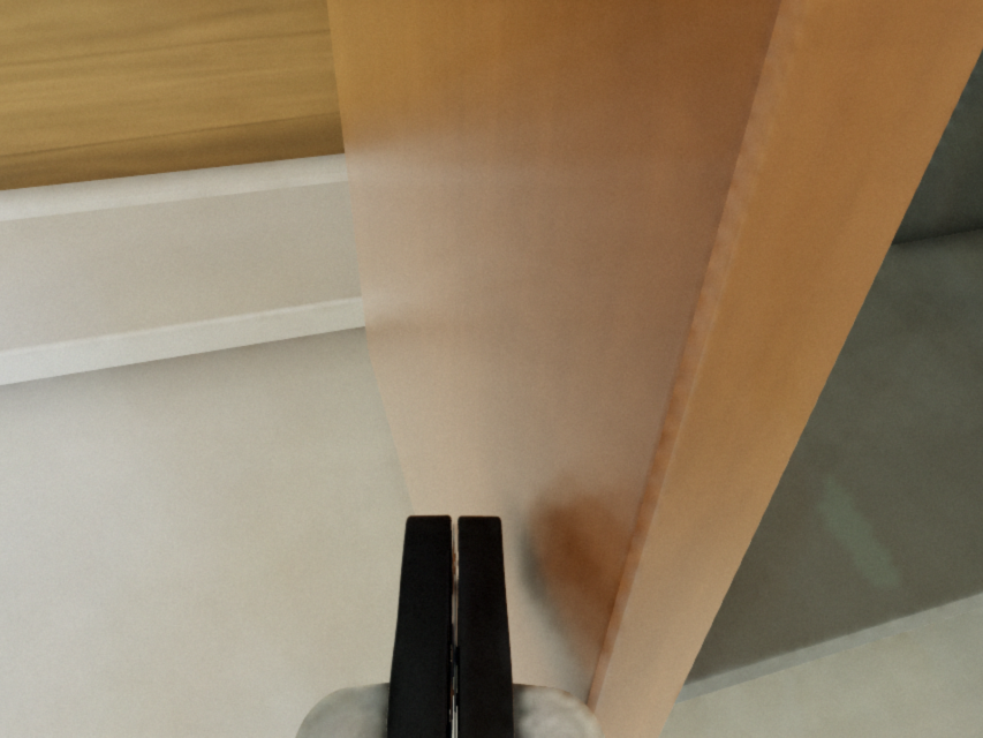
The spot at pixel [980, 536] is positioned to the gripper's right.
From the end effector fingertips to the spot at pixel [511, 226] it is 57 mm.
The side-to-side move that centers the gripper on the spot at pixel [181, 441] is 146 mm left.
